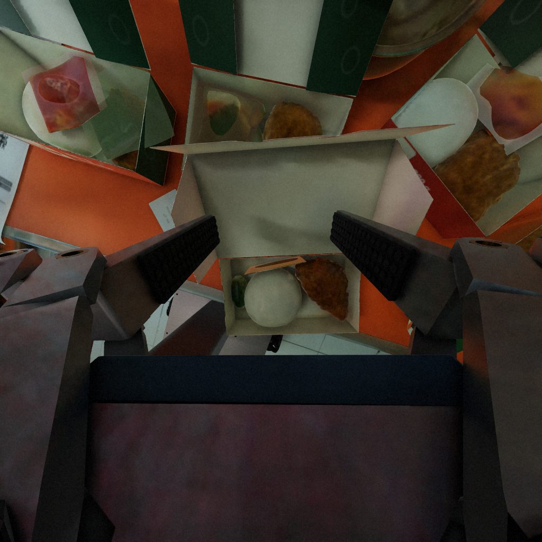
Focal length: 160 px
How much distance separates the camera from the rice at 268,297, in inches? A rough figure will do. Answer: about 9 inches
Which sits further from the lens, the red sauce sachet at 61,100 or pixel 191,512? Answer: the red sauce sachet at 61,100
Estimate the distance between the camera and pixel 260,116. (Unit: inches) A rough figure will do. Answer: about 7 inches
how far away is pixel 330,143 from the camera in this shot
(Unit: inches) A rough figure will do. Answer: about 5 inches
Please tell me whether pixel 209,305 or pixel 22,231 is farther from the camera. Answer: pixel 209,305
What distance is there between the red sauce sachet at 61,100 and pixel 209,305, in inches? A rough figure will do. Answer: about 25 inches
Is distance camera to pixel 116,172 smaller than 20 inches? Write 1 for yes and 0 for no. Answer: 1
Calculate the distance from pixel 116,172 to the rice at 268,297. (Unit: inches) A rough figure will do. Answer: about 11 inches
